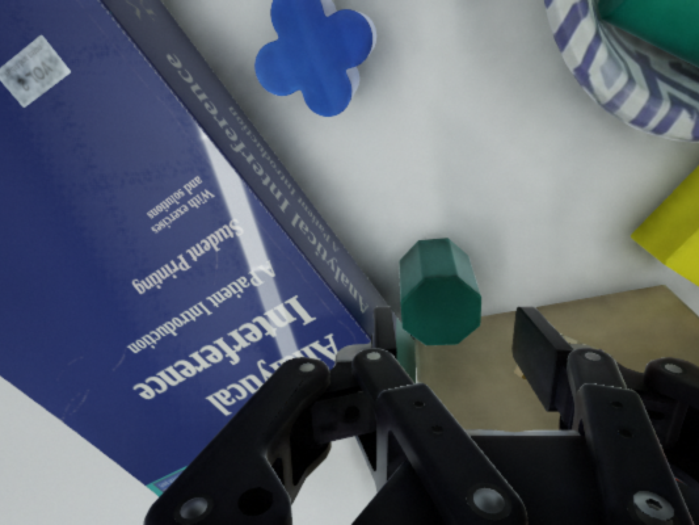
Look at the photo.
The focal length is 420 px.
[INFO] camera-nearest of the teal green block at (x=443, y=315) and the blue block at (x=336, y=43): The blue block.
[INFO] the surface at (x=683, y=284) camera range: 22.2 centimeters.
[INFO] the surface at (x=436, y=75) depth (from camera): 18.4 centimeters.
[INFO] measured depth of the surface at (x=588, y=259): 22.0 centimeters.
